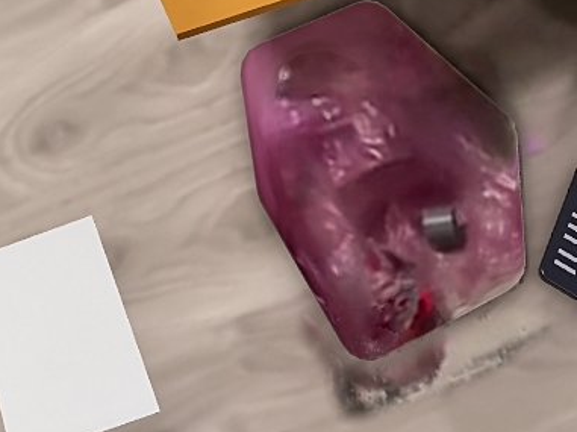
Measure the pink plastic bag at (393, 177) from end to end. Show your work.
Physical size ≈ 21.8 cm
Edge pixels: (310, 21), (466, 312)
Apparent size = √((466 - 310)² + (312 - 21)²) = 330 px
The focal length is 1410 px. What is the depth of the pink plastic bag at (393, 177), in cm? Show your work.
Depth = focal length · physical size / apparent size = 1410 · 21.8 / 330 = 93.1 cm
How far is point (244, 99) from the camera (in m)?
0.953
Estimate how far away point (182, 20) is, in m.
0.720
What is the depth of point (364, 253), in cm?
90.4
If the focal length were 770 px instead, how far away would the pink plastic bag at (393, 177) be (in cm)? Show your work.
Depth = focal length · physical size / apparent size = 770 · 21.8 / 330 = 50.9 cm
